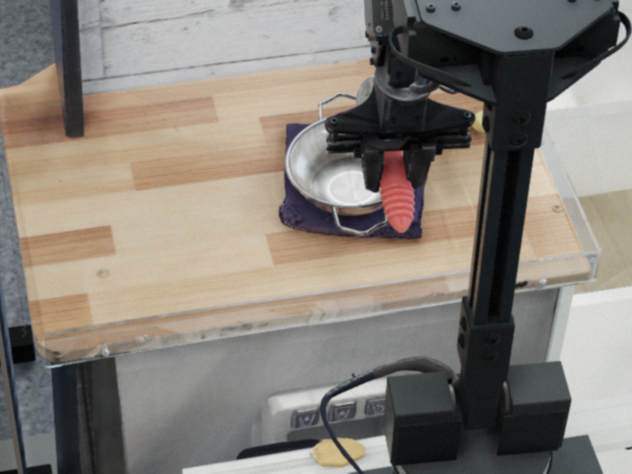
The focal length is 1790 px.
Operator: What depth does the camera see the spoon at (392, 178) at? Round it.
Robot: It's 1.2 meters away.
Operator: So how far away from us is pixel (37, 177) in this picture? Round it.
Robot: The depth is 1.3 meters.
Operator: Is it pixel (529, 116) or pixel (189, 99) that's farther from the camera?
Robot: Pixel (189, 99) is further.
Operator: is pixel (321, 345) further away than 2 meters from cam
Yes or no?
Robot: no
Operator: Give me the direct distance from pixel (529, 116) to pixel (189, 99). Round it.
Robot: It's about 0.6 meters.
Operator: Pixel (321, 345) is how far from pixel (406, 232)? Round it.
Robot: About 0.1 meters, straight-line.
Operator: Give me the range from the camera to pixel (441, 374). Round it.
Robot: Estimated at 1.0 meters.
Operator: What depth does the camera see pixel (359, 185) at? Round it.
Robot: Its depth is about 1.3 meters.
